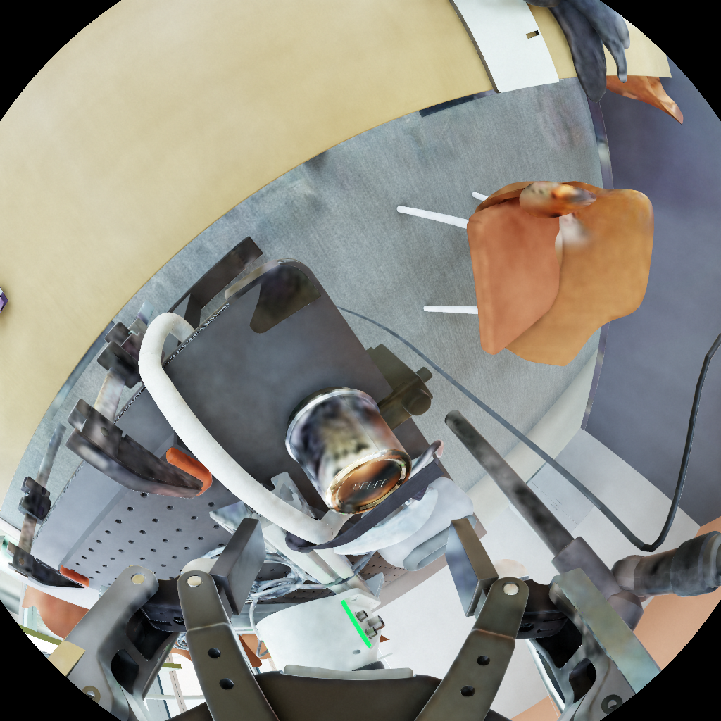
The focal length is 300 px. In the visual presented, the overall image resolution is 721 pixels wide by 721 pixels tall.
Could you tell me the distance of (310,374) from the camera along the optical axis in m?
0.20

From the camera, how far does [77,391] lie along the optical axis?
30.01 inches

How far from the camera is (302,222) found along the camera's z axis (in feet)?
3.01

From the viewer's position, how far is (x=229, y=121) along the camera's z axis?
17.5 cm

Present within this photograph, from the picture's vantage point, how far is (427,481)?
173 mm

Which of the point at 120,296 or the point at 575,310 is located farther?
the point at 575,310

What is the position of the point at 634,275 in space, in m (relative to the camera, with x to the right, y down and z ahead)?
(1.019, -0.315, 0.742)

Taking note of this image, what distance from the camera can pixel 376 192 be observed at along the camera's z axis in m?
0.97

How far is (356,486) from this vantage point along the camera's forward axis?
0.17m

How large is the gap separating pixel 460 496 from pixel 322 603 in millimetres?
220

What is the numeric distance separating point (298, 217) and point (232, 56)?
800 mm

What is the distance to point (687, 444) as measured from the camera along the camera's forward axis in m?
0.09

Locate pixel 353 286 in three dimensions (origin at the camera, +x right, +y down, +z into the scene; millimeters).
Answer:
(-28, -284, 1116)

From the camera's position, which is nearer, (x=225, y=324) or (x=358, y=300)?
(x=225, y=324)

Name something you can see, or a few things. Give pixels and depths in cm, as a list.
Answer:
- chair (598,271): 84.3 cm
- grey cable coil (293,576): 28.0 cm
- white board (510,59): 21.8 cm
- metal cup (345,432): 17.2 cm

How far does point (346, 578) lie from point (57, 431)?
1.505ft

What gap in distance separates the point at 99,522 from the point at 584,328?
135.2cm

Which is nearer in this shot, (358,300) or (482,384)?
(358,300)
